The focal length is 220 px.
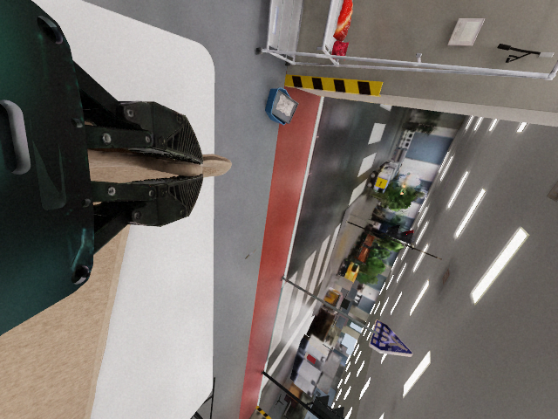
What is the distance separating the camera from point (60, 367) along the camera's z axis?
13.84 inches

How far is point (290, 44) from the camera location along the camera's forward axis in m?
1.646

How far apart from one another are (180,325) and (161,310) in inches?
4.18

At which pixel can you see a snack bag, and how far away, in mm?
(341, 22), 1324 mm

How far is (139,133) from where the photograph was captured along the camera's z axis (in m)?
0.108

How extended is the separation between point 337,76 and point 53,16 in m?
1.772

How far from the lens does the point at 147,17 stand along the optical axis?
3.041 ft

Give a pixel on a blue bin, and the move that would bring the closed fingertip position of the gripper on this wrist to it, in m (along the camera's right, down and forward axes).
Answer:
(282, 114), offset (0.101, -0.777, 1.660)

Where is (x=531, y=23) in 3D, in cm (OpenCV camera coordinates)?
(128.9, -95.0, 110.1)

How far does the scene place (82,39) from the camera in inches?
9.90

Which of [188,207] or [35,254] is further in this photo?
[188,207]

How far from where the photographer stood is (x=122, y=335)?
0.440 m

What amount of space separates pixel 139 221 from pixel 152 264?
39.3 centimetres

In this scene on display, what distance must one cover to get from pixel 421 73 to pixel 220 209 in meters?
1.676

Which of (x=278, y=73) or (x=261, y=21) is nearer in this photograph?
(x=261, y=21)

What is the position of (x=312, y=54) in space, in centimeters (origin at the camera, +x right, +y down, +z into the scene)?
(21.0, -96.7, 134.7)

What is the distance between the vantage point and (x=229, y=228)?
6.362ft

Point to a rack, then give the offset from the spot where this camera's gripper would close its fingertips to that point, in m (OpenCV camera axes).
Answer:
(283, 19), offset (0.108, -1.274, 1.294)

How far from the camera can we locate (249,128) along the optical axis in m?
1.709

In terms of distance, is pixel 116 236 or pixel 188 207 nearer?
pixel 188 207
